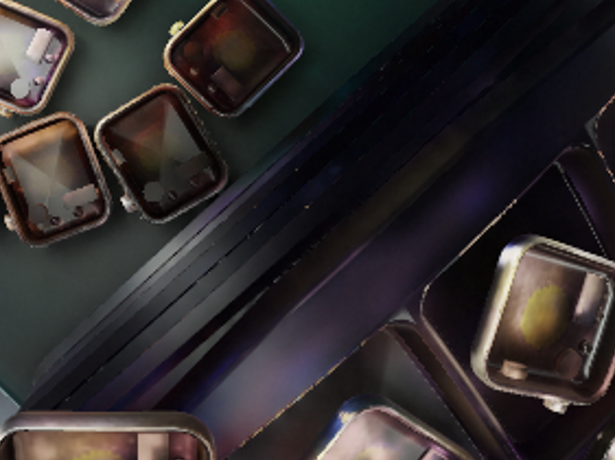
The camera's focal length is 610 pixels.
> Compute the depth of the spot at pixel [145, 257] in camera coordinates.
[1] 23 cm
[2] 48 cm
[1] 23 cm
> Compute the depth of the spot at pixel [456, 412] in camera coordinates.
[1] 28 cm
[2] 15 cm
[2] 15 cm
> Compute the depth of the spot at pixel [381, 292] in camera coordinates.
[1] 6 cm
[2] 13 cm
[2] 13 cm
> Compute the depth of the spot at pixel [239, 73] in camera coordinates.
[1] 5 cm
[2] 23 cm
[3] 9 cm
[4] 14 cm
[2] 23 cm
> Compute the depth of the spot at pixel [583, 323] in camera coordinates.
[1] 8 cm
[2] 15 cm
[2] 15 cm
> Compute the depth of the spot at pixel [537, 69] in camera coordinates.
[1] 8 cm
[2] 13 cm
[3] 21 cm
[2] 13 cm
